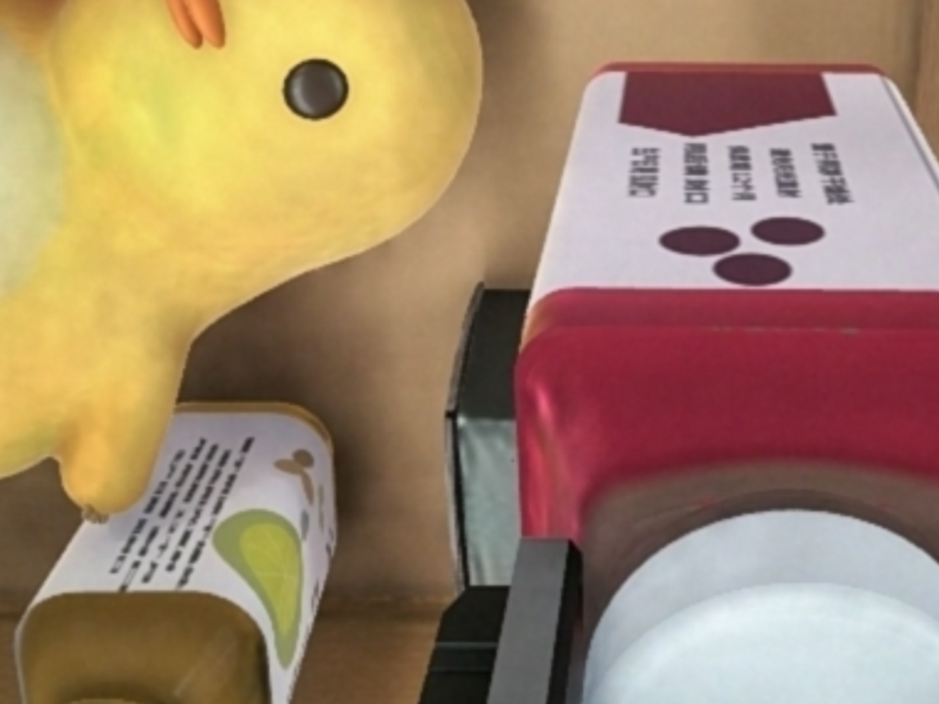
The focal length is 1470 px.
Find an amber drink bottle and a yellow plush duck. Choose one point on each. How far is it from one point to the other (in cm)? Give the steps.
Amber drink bottle: at (127, 618), depth ~ 34.8 cm
Yellow plush duck: at (218, 62), depth ~ 32.2 cm
Gap in the image plane ~ 12.9 cm
Depth gap = 34.8 - 32.2 = 2.6 cm
Straight-line distance = sqrt(gap in the image plane**2 + depth gap**2) = sqrt(12.9**2 + 2.6**2) = 13.2 cm
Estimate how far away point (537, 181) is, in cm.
43.6
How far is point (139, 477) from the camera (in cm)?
36.8
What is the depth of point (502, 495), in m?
0.369
